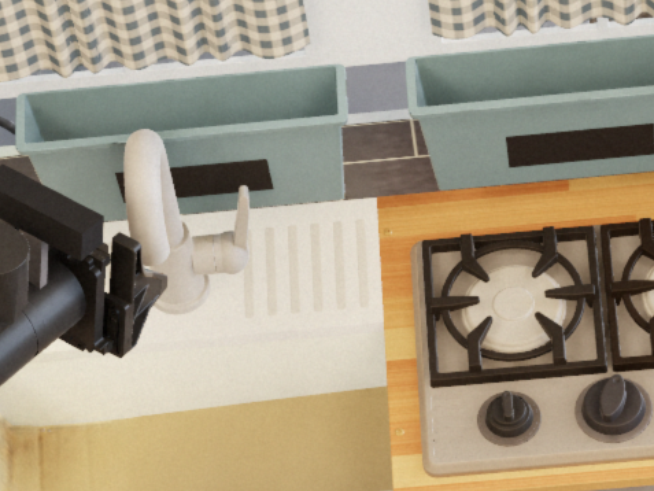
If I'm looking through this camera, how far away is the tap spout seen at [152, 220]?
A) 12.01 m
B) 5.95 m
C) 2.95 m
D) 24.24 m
C)
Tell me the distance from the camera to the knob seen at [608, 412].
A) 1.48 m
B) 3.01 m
B)
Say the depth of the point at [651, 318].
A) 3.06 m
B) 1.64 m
A)
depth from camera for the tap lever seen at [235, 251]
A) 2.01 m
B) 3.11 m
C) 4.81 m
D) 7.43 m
B)
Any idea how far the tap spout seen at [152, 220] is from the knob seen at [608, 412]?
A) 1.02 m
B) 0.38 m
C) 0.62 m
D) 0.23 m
B)
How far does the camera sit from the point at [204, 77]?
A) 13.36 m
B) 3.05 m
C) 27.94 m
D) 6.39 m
B)
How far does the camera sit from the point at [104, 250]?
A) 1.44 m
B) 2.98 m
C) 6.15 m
B)
